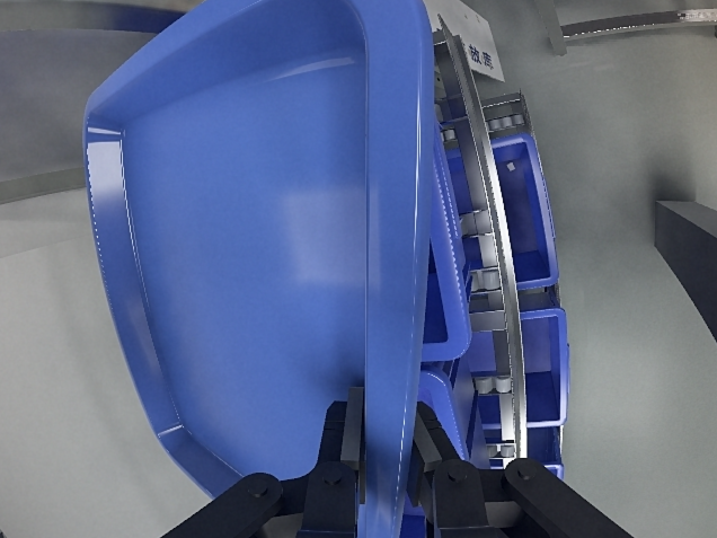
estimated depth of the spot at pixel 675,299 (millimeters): 839
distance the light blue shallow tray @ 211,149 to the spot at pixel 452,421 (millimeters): 325
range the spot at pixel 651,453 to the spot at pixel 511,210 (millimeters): 1152
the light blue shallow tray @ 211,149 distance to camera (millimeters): 143
